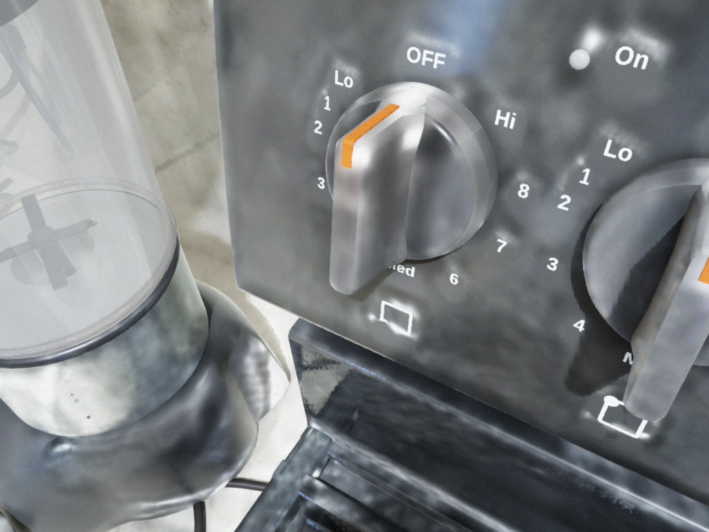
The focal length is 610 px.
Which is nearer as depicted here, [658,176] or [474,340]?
[658,176]

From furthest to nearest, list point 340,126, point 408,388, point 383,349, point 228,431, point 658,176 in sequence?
point 228,431
point 408,388
point 383,349
point 340,126
point 658,176

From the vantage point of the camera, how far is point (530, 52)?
0.450ft

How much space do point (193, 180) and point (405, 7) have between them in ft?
1.14

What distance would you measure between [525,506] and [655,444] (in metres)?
0.12

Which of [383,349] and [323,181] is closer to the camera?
[323,181]

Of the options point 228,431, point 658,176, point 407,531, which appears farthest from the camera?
point 228,431

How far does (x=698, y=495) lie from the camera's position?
171 millimetres

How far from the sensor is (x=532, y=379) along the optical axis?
0.595 feet

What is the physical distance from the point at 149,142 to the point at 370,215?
0.37 meters

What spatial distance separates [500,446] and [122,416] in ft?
0.62

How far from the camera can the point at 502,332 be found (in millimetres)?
178

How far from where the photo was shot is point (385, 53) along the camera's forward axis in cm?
15.6

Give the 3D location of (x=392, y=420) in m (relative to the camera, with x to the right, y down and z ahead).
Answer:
(0.018, 0.075, 0.293)

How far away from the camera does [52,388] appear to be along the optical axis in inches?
11.04

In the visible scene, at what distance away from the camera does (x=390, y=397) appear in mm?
279

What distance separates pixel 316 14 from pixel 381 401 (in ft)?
0.60

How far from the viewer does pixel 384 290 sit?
195 millimetres

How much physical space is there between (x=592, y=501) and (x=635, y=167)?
0.16 m

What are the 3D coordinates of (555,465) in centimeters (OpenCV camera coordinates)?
(8.0, 7.9, 24.1)

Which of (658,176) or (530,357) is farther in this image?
(530,357)

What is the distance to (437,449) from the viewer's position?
0.940 ft

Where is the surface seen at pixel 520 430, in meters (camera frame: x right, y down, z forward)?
(0.068, 0.068, 0.249)
